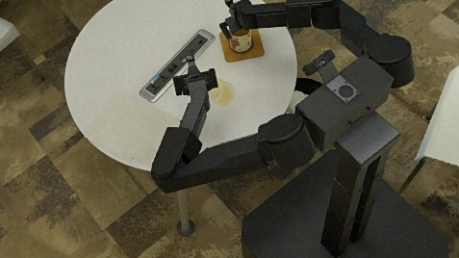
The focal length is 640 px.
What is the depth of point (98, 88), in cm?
245.8
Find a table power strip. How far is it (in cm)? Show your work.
Pixel: (202, 36)
Edges: (145, 99), (209, 31)
Size in pixels = √((209 − 145)² + (99 − 31)²) = 93 px
Actual size ≈ 38.0 cm
Distance from the camera = focal length × actual size ÷ size in pixels = 640 × 38.0 ÷ 93 = 261.5 cm
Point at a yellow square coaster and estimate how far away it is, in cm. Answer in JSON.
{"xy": [255, 48], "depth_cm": 244.9}
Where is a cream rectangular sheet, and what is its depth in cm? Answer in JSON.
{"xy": [102, 133], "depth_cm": 233.7}
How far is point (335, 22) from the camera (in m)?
2.119
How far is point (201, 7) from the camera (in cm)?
261.0
